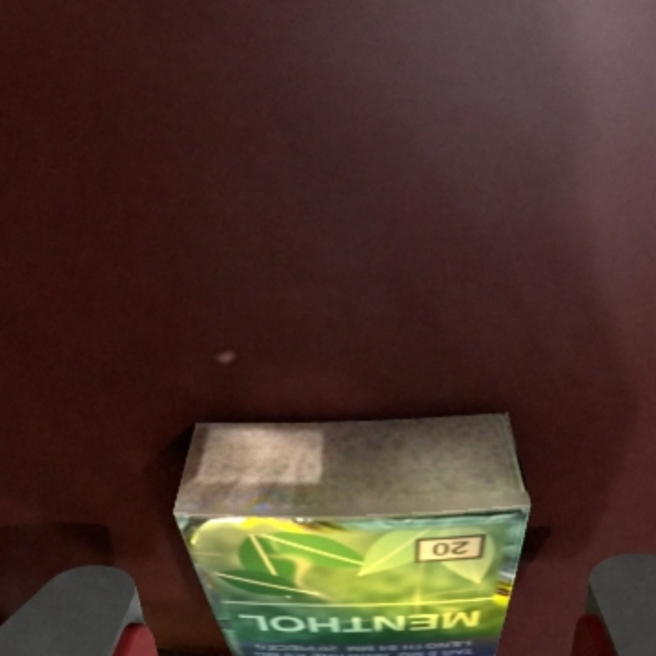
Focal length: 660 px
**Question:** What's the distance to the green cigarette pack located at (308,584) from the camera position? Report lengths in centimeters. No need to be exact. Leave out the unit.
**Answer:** 12

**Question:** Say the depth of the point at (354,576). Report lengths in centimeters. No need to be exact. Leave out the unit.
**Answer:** 12

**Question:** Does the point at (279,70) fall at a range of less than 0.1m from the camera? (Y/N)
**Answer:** Y.

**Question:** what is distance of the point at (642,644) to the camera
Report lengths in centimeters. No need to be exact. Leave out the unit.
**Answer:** 9

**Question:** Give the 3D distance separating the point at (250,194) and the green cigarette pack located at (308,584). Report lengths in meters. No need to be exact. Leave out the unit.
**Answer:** 0.07

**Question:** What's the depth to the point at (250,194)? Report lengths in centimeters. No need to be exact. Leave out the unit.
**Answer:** 10

